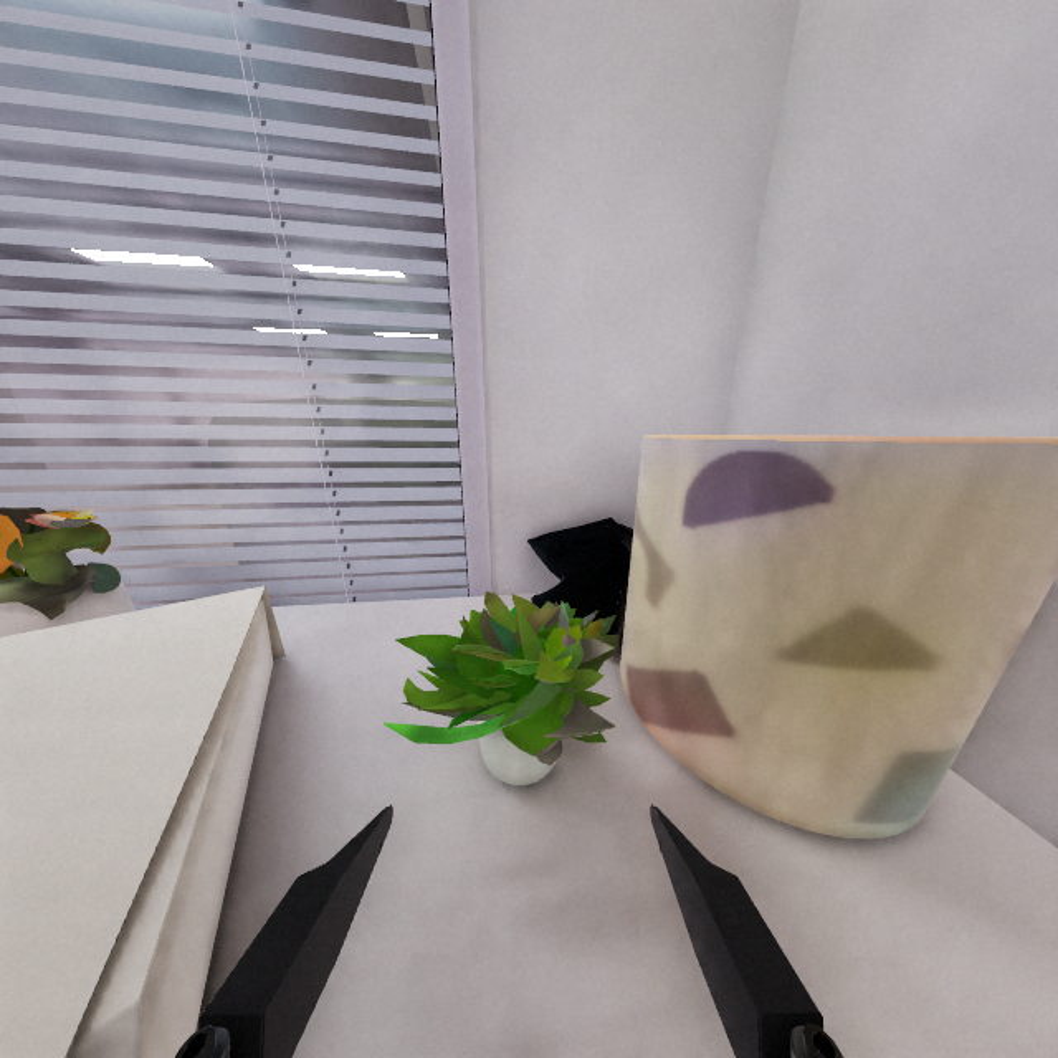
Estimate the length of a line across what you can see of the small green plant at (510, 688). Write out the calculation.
Physical size ≈ 9.9 cm
Edge pixels: (425, 677), (606, 702)
Size in the image = √((606 - 425)² + (702 - 677)²) = 183 px
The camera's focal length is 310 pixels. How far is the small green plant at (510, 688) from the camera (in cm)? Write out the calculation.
Distance = focal length · physical size / size in the image = 310 · 9.9 / 183 = 16.8 cm
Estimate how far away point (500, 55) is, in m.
0.252
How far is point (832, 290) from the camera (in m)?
0.249
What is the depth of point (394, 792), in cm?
17.3
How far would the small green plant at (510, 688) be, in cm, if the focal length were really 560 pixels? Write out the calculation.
Distance = focal length · physical size / size in the image = 560 · 9.9 / 183 = 30.3 cm
